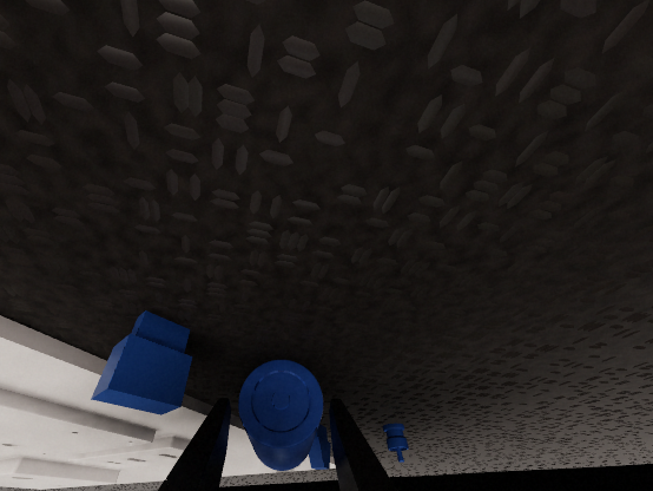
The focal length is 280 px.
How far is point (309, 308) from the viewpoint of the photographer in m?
0.087

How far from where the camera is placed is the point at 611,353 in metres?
0.126

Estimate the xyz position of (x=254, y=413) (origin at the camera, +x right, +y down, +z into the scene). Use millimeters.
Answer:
(-28, 63, 91)

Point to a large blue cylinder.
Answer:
[281, 436]

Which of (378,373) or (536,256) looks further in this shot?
(378,373)

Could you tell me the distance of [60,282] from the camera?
67 mm

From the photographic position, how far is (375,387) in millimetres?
137

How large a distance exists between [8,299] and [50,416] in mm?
80

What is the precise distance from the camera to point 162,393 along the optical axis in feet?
0.220

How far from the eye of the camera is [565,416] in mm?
190

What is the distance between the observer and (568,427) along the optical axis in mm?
213

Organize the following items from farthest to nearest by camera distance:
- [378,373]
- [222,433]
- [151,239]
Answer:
[378,373] > [222,433] > [151,239]

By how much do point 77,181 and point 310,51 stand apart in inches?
1.98

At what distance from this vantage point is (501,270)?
84 mm

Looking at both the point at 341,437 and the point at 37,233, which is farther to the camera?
the point at 341,437

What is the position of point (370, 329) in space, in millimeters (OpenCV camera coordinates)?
(14, 32, 99)

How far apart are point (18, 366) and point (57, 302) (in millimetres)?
45

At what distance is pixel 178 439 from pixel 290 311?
0.163 meters
